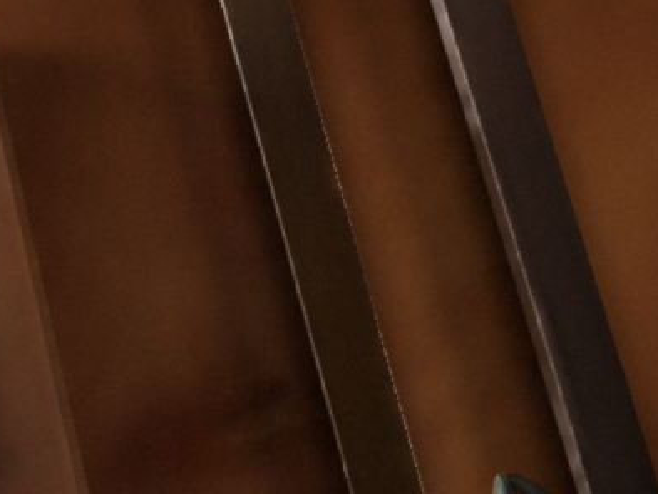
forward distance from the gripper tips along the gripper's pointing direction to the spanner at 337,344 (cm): 16.9
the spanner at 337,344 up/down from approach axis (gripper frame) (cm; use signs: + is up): -8.4
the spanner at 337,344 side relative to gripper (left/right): right
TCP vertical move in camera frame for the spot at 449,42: up
